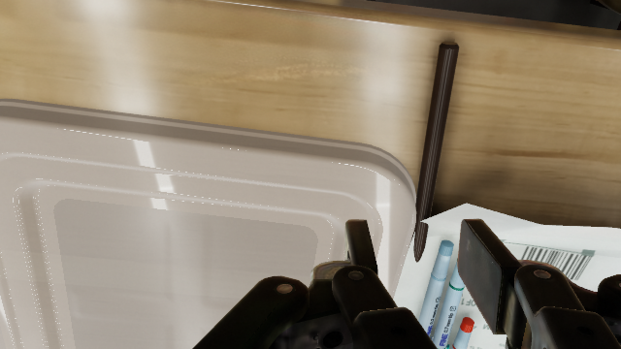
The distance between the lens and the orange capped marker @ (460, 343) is 33.6 cm.
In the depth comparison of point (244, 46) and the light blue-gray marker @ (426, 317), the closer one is point (244, 46).
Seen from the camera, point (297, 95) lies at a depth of 25.7 cm.
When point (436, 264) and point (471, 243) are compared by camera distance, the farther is point (436, 264).
